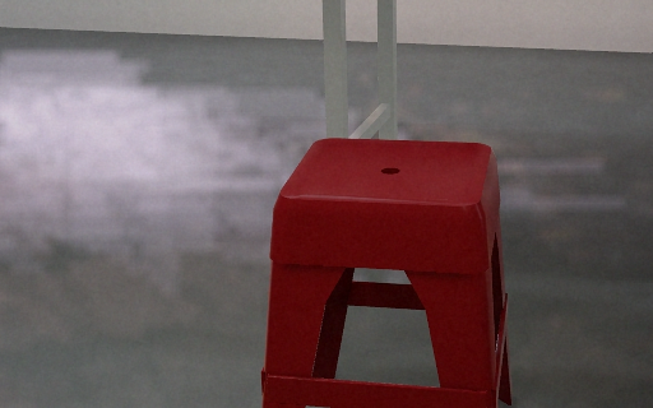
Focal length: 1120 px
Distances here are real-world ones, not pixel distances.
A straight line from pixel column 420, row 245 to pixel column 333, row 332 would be 0.5 metres long.
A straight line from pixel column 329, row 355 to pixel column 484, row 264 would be 0.5 metres long.
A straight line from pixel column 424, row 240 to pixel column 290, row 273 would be 0.2 metres long.
